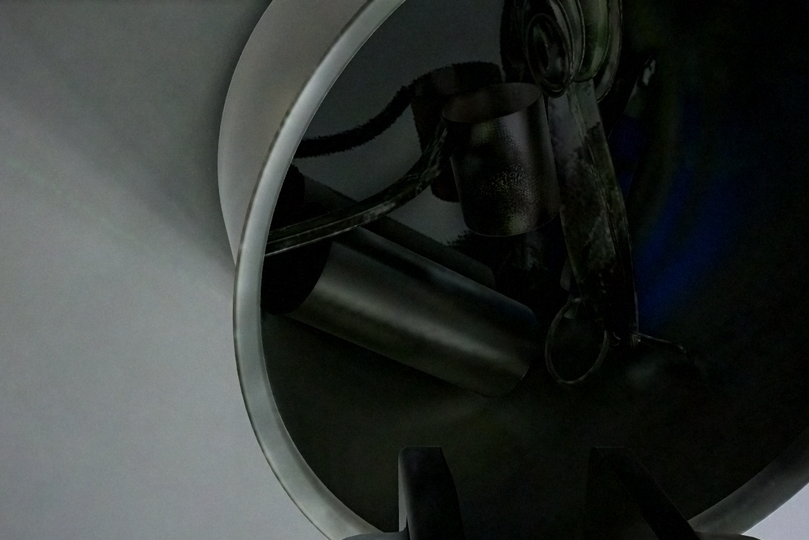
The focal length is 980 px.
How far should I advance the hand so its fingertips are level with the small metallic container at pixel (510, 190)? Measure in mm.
127 millimeters.
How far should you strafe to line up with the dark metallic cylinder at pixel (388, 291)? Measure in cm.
Left 1.4 centimeters.
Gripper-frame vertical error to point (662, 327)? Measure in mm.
Down 11 millimeters.
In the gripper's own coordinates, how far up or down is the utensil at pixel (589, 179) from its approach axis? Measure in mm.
Up 38 millimeters.
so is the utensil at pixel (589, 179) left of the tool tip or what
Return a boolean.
False
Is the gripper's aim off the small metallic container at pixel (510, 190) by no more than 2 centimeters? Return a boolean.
False
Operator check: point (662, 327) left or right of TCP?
Right.
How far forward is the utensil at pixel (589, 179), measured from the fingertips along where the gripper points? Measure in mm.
133 millimeters.
